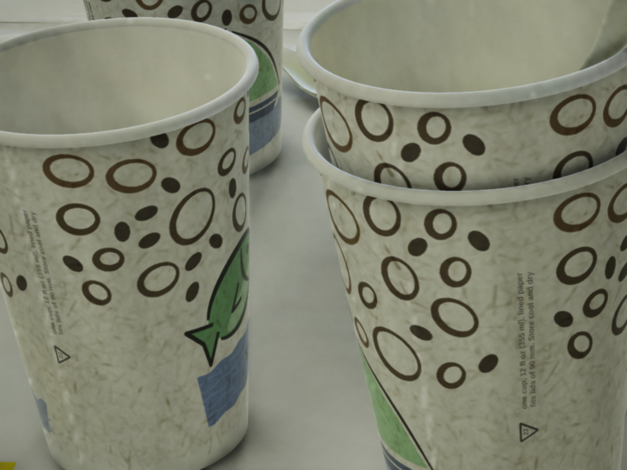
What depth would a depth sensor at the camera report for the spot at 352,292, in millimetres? 560
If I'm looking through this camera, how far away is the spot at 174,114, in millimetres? 651
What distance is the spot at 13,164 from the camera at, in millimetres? 581
